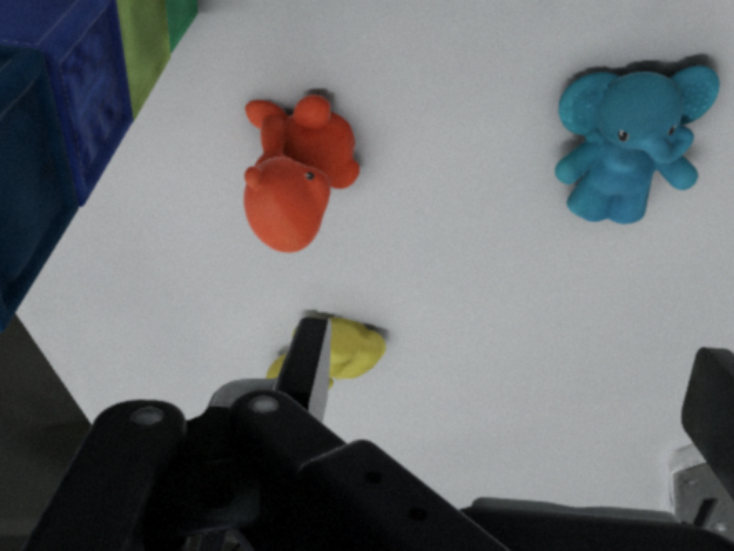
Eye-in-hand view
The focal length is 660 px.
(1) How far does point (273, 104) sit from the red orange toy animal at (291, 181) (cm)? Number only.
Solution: 6.5
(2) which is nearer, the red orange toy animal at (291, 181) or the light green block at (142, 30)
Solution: light green block
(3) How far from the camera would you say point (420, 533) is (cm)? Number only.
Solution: 8.0
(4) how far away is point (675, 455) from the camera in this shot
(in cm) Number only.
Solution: 57.0
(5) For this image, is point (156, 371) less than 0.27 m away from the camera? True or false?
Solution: false
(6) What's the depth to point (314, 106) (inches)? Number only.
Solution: 13.6
